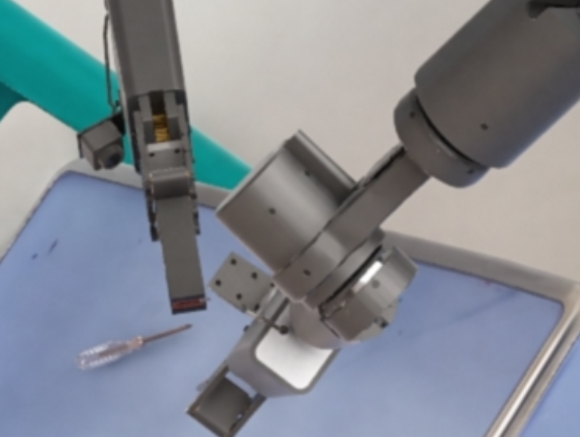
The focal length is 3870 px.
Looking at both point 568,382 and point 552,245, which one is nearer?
point 568,382

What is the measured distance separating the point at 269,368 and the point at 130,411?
1.196 ft

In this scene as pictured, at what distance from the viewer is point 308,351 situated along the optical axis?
2.26 m

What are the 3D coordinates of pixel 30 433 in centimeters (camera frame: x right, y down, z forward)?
(-17.9, 14.8, 267.0)

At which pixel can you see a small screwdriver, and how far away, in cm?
(93,354), 265.3 cm

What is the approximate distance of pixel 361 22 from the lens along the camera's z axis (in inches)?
161.78

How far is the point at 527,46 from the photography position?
2.00m

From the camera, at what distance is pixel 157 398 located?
259.7 centimetres

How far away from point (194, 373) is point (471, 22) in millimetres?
608

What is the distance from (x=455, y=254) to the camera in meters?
2.48

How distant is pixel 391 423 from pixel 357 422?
31mm

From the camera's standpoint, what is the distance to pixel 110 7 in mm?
2585

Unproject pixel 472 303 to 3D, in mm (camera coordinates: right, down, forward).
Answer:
(115, 53, 2437)

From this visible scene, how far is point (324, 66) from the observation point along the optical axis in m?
4.11

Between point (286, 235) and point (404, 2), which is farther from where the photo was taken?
point (404, 2)

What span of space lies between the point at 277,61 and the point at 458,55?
214.2cm

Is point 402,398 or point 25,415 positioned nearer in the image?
point 402,398

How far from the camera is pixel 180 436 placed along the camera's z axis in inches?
100.55
